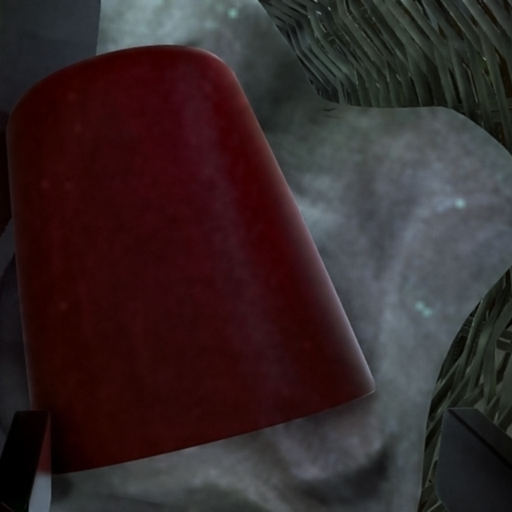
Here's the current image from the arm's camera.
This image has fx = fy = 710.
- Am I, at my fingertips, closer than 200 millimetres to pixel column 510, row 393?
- yes
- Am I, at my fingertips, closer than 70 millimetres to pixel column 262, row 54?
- no
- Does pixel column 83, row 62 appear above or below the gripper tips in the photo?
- above
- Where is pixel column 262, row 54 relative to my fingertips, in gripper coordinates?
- right by 15 millimetres; up by 86 millimetres; forward by 61 millimetres
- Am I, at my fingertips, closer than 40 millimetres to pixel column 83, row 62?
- no
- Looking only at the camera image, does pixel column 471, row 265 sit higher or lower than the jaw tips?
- higher
